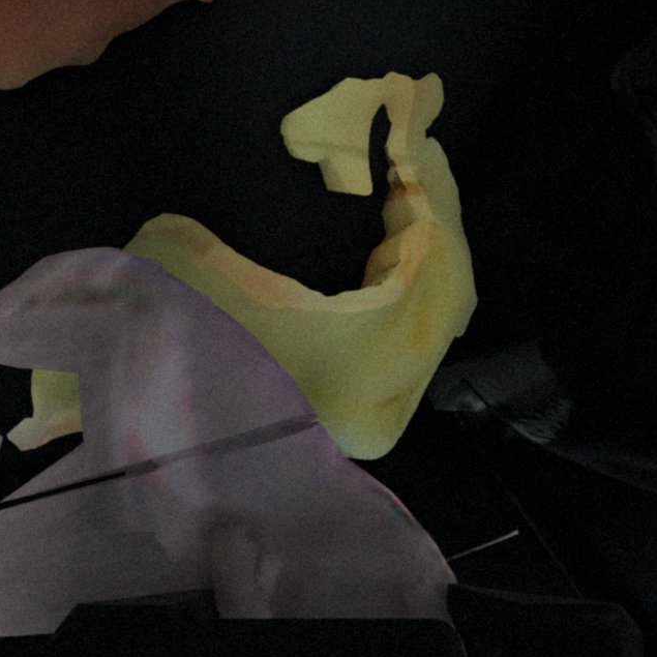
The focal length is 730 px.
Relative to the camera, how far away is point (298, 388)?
0.170 metres

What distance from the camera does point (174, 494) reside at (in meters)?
0.165

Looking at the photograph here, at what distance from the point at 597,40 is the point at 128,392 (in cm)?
40.8

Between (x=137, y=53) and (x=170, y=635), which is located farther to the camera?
(x=137, y=53)

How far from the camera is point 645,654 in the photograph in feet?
1.766

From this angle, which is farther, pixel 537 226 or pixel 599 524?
pixel 599 524

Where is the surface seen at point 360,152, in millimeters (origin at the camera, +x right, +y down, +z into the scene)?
(18, -99, 412)

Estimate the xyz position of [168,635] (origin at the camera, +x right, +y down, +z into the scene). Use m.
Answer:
(-0.027, 0.052, 0.123)

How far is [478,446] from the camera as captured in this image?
0.641 meters

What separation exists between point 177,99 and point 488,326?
254mm

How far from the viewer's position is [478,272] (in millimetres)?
479

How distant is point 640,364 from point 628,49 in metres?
0.197

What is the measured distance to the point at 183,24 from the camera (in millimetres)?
331

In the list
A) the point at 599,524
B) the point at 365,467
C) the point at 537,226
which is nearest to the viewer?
the point at 537,226

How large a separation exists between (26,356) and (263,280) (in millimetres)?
216

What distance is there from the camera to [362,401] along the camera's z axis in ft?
1.415

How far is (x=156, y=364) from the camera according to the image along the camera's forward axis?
170 mm

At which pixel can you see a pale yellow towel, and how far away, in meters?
(382, 344), 0.418 meters
